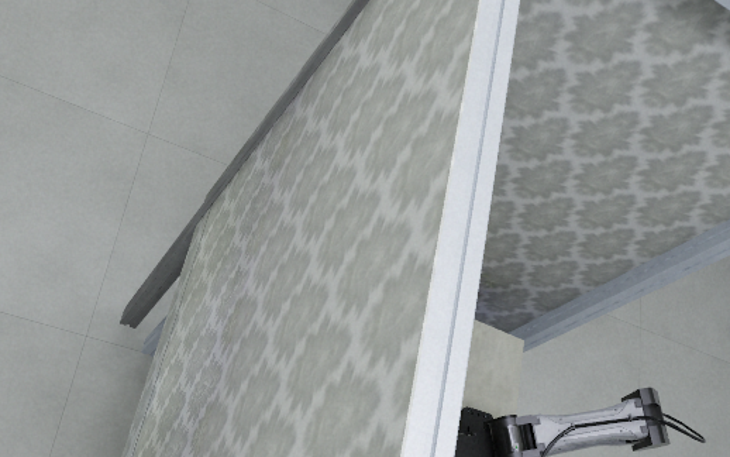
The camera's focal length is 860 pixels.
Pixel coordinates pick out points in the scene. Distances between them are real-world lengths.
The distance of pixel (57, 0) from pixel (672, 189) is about 6 feet.
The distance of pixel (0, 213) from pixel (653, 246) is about 5 feet.
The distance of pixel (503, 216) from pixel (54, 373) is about 4 feet.
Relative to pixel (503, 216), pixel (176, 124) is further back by 3 feet.
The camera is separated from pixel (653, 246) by 5 feet.
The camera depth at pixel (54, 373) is 7 feet.
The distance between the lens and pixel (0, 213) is 7 feet.
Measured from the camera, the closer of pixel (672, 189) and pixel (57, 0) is pixel (672, 189).
